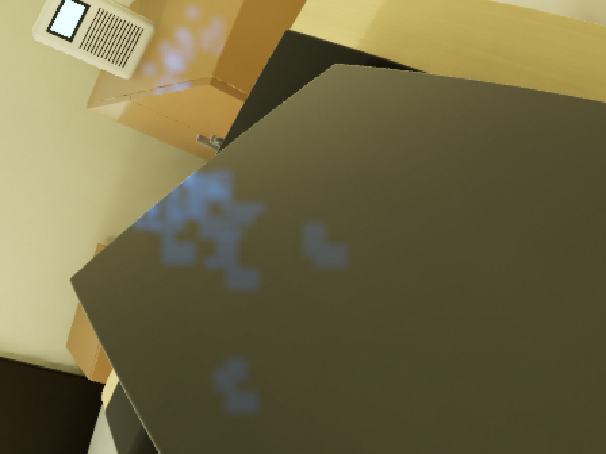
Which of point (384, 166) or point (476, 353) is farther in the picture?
point (384, 166)

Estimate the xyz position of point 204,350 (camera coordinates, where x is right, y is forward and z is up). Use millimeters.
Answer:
(-39, 233, -49)

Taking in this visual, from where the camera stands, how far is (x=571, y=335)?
158 millimetres

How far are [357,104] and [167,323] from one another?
0.536 ft

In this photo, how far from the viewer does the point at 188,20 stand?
1480 millimetres

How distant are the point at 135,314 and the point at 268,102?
279 millimetres

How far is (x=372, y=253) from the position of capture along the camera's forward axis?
23.0cm

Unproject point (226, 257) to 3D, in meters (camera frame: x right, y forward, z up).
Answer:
(-0.036, 0.278, -0.014)

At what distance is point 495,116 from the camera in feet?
0.858

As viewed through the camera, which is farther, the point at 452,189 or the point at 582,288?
the point at 452,189

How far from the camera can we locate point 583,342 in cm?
15.4

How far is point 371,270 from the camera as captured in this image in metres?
0.222

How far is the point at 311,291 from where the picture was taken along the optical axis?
0.754 ft

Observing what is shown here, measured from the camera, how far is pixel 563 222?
19.3cm

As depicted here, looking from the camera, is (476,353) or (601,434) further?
(476,353)

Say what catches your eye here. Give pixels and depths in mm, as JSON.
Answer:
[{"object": "laptop", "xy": [378, 283], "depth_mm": 215}]

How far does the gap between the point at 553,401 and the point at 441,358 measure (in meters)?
0.039

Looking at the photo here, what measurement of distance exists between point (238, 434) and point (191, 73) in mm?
1224
